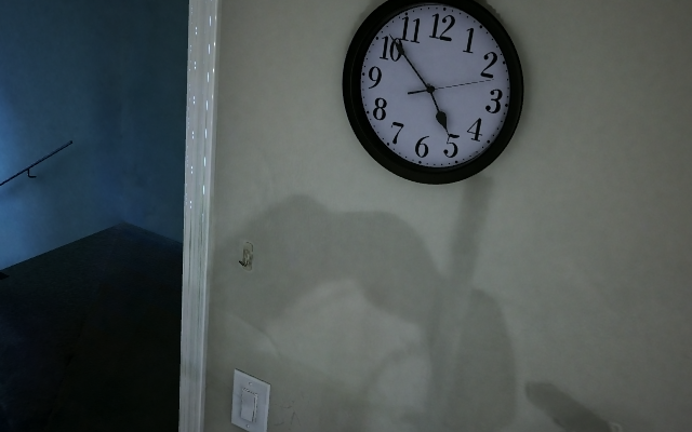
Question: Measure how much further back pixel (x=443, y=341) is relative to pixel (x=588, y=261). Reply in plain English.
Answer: by 5.6 inches

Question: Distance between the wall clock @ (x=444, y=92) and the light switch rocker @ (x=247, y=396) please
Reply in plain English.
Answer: About 27.0 inches, straight-line.

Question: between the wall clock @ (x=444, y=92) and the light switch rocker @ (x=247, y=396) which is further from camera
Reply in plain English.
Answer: Probably the light switch rocker.

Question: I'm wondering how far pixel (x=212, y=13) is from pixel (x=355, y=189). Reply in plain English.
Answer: That's roughly 13.6 inches.

